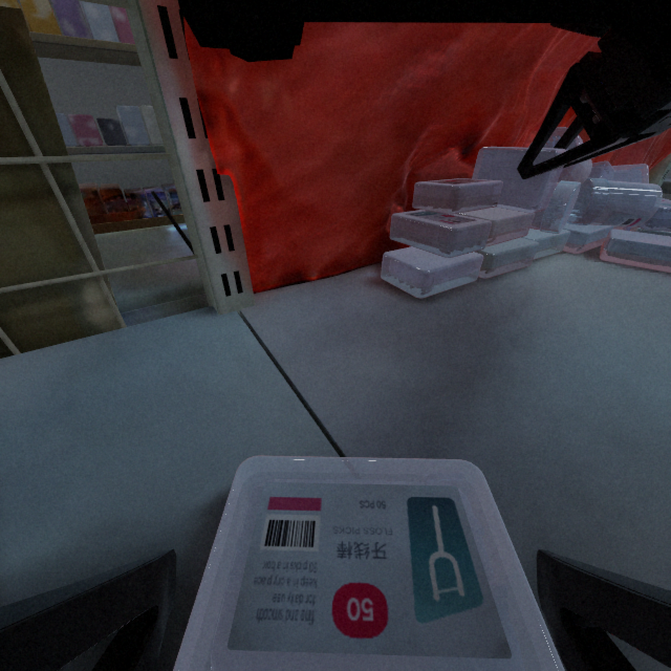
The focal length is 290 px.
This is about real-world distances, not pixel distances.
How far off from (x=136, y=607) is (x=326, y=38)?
24.3 centimetres

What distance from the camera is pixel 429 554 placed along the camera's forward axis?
75mm

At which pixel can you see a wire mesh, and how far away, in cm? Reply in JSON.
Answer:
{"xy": [39, 158], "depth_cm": 15.6}

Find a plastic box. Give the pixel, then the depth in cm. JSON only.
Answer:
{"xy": [505, 158], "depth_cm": 30.1}

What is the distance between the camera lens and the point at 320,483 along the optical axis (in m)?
0.090

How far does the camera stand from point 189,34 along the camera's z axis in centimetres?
13.2

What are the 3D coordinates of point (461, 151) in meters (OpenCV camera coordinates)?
(0.139, -0.202, 0.318)

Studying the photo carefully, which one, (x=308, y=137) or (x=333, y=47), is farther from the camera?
(x=308, y=137)

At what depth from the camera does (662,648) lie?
0.047m

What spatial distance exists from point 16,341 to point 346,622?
10.49 inches

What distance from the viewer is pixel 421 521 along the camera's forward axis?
8.1 centimetres

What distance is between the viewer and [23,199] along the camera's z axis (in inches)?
6.79

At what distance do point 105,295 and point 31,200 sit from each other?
0.218 ft

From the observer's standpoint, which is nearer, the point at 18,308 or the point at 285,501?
the point at 285,501

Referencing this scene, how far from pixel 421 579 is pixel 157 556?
0.066m

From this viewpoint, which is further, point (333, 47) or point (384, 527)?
point (333, 47)

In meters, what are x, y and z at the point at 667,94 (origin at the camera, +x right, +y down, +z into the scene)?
(0.211, -0.153, 0.184)

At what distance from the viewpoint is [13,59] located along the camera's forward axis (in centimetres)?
14.9

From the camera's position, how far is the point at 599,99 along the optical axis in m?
0.211
